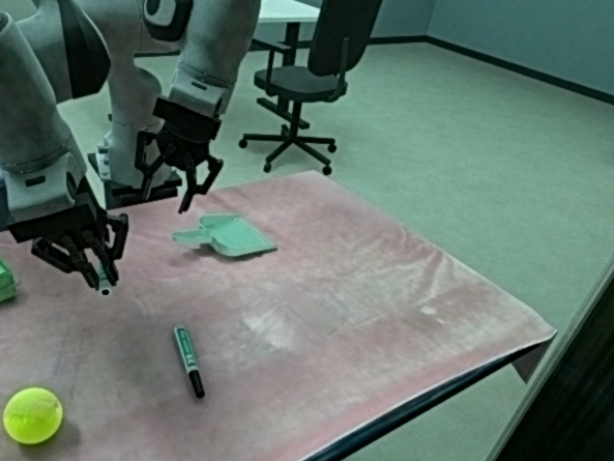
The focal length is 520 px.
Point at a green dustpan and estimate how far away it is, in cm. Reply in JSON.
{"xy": [233, 240], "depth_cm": 107.5}
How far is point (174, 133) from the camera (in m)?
0.756
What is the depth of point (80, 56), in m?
0.592
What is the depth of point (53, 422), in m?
0.633
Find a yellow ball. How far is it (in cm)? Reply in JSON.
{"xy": [28, 405], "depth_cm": 62.0}
